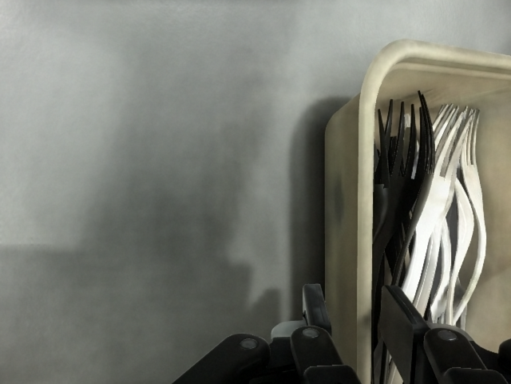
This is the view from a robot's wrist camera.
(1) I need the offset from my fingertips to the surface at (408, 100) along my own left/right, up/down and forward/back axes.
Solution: 35 mm to the right; 84 mm up; 55 mm forward
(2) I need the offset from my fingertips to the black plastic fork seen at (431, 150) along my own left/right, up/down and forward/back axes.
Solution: 42 mm to the right; 61 mm up; 38 mm forward
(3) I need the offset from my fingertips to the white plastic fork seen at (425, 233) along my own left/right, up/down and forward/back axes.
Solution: 46 mm to the right; 18 mm up; 48 mm forward
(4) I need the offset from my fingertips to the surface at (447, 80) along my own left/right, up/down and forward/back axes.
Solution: 48 mm to the right; 93 mm up; 40 mm forward
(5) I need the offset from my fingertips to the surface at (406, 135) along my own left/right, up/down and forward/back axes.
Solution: 39 mm to the right; 67 mm up; 67 mm forward
